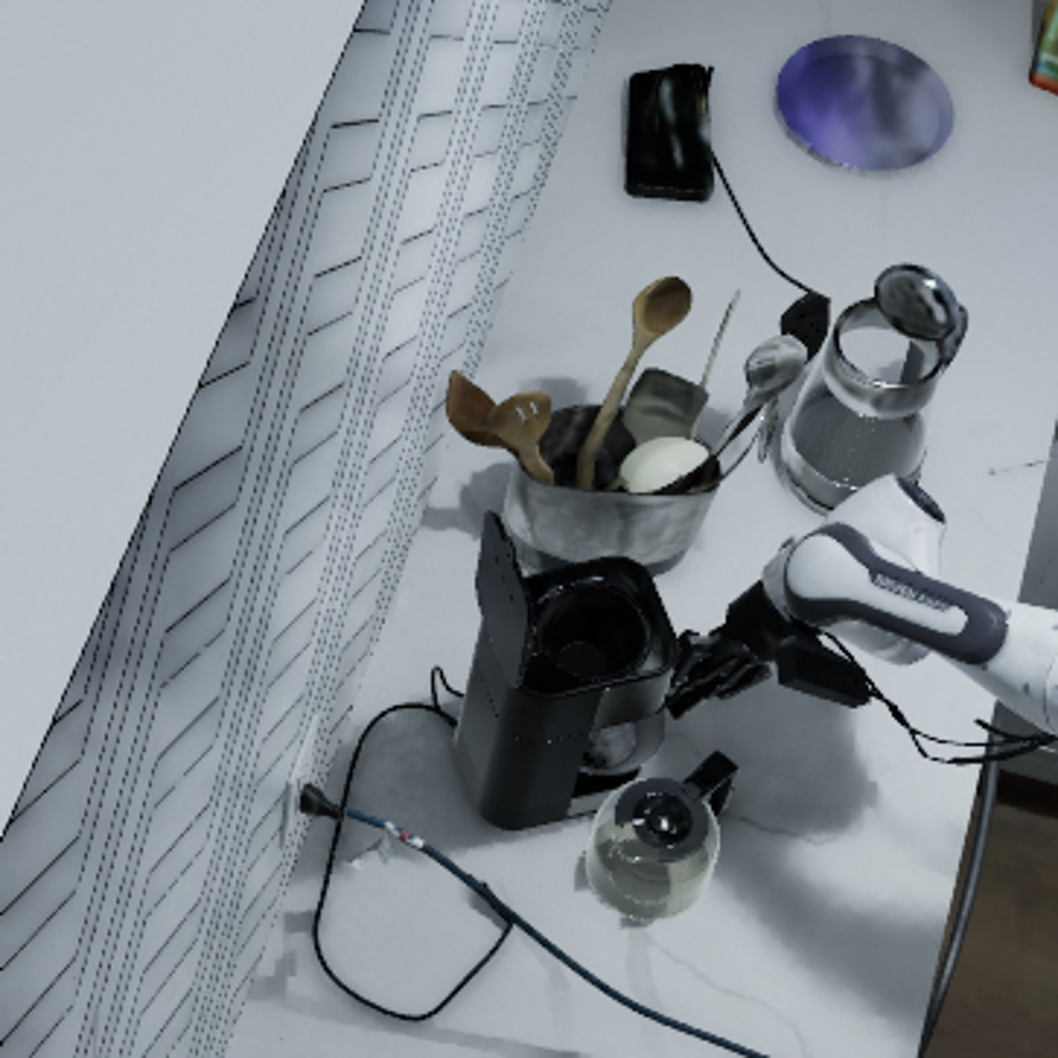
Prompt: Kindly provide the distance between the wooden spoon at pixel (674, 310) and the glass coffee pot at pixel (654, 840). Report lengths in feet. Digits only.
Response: 1.8

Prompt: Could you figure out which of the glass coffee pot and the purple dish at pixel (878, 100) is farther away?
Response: purple dish

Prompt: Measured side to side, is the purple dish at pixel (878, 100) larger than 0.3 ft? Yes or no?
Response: Yes.

